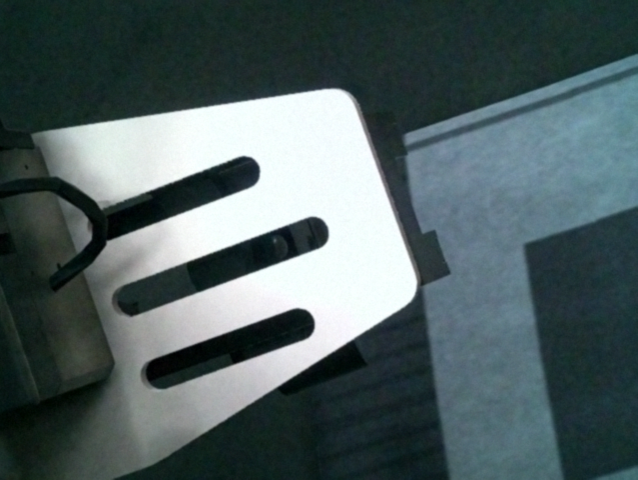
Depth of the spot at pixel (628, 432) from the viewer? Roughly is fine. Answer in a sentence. The spot at pixel (628, 432) sits about 0.59 m away.
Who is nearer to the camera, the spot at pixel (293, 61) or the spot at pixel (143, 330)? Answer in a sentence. The spot at pixel (143, 330) is closer to the camera.
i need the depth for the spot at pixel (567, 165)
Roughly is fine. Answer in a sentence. It's 0.63 m away.
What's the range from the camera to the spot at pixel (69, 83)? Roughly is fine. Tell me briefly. Depth: 0.72 m.
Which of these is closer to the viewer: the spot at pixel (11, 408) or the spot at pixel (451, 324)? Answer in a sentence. Pretty sure it's the spot at pixel (11, 408).
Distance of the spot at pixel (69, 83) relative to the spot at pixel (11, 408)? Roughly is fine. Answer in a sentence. It comes to 0.30 m.
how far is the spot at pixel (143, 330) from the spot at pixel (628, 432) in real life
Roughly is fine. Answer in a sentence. The distance is about 0.15 m.
